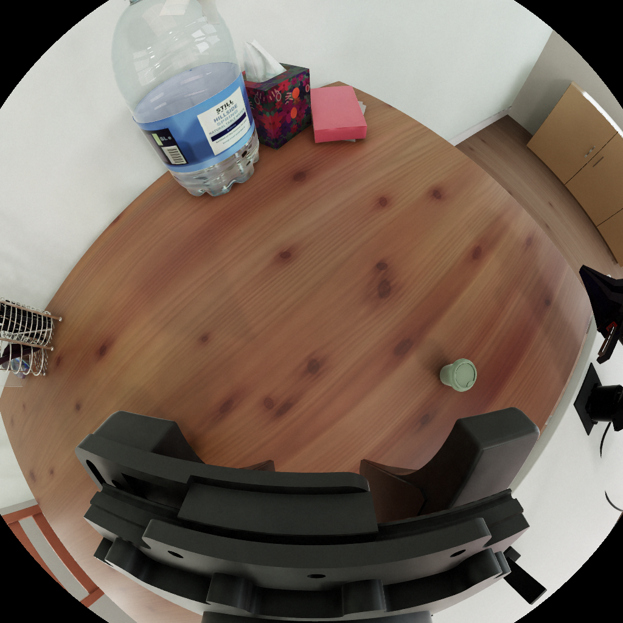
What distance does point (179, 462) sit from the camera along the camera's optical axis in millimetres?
35

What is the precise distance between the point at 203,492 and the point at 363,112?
54.5 cm

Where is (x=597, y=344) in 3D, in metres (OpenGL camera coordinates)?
(0.515, -0.059, -0.249)

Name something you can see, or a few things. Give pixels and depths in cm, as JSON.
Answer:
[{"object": "large clear water bottle", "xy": [182, 75], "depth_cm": 14.6}, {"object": "pink box", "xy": [331, 120], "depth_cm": 33.0}, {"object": "wire utensil holder", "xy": [43, 346], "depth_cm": 26.8}]

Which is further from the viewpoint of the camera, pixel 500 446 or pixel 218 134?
pixel 218 134

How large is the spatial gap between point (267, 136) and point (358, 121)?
148 mm

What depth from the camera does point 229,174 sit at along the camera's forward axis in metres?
0.302

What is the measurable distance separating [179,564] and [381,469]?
9.4 centimetres

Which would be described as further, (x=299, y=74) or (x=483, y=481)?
(x=299, y=74)

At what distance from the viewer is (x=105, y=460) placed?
0.102 feet

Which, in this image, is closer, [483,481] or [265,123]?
[483,481]

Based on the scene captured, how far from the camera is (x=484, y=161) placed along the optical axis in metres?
1.251

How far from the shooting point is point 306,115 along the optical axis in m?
0.342

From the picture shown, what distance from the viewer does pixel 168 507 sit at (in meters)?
0.031

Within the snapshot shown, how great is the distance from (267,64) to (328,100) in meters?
0.143

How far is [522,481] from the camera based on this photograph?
0.707 ft

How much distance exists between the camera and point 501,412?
0.044m

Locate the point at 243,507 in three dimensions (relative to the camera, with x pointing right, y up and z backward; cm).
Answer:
(-1.0, -2.9, -2.9)
